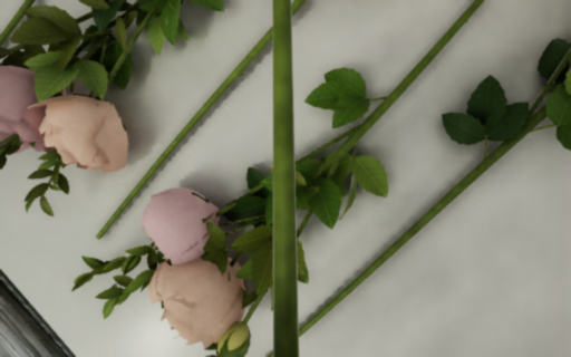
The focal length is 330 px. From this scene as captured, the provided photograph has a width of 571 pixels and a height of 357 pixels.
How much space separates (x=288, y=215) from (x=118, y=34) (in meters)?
0.225

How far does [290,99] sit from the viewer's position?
88 millimetres

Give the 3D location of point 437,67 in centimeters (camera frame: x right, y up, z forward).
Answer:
(11.6, 8.4, 24.9)

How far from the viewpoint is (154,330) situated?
0.898 ft

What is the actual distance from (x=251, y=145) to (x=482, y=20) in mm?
198

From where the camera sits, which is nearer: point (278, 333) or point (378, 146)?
point (278, 333)

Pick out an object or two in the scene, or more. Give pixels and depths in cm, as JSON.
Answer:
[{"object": "artificial flower", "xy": [288, 220], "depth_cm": 8.4}]

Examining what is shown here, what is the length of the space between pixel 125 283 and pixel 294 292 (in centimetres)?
19.5

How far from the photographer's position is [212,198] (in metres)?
0.267

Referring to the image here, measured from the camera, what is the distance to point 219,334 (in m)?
0.211

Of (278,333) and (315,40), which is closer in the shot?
(278,333)

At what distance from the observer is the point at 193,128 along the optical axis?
267 mm

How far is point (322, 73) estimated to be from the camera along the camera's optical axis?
0.842 ft

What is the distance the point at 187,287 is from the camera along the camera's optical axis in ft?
0.683

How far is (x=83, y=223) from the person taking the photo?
277 mm

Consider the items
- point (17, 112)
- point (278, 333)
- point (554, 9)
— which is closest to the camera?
point (278, 333)

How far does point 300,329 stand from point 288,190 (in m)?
0.203

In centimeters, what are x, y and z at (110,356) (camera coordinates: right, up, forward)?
(-14.8, -15.1, 27.8)
